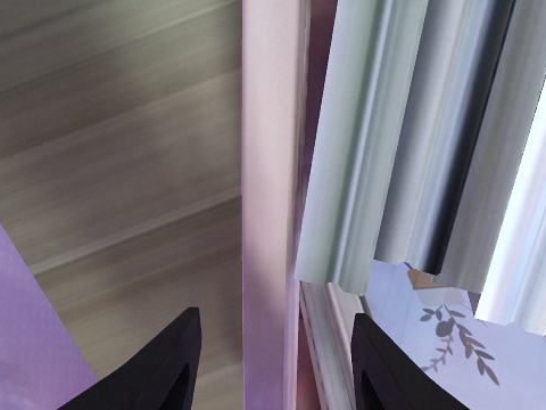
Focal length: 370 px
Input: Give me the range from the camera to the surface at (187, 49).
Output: 25.5cm
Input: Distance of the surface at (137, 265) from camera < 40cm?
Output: yep
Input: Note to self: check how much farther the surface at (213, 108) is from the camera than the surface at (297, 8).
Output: 17.1cm
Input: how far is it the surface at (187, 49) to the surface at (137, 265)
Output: 16.5cm
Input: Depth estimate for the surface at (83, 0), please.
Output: 24.1cm
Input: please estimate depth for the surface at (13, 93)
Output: 25.0cm
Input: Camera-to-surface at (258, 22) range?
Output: 9.5cm
